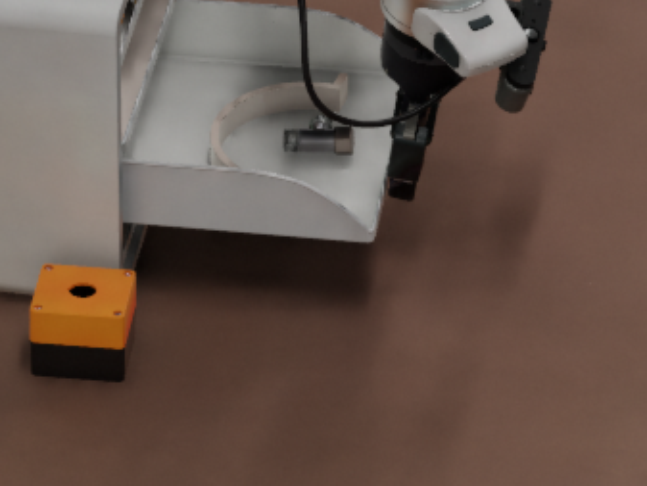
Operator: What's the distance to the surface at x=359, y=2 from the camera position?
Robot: 4.82 m
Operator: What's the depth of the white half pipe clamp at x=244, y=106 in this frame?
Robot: 4.45 m
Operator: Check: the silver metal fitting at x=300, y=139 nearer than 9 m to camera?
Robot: yes
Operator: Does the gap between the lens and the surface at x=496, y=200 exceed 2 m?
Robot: yes
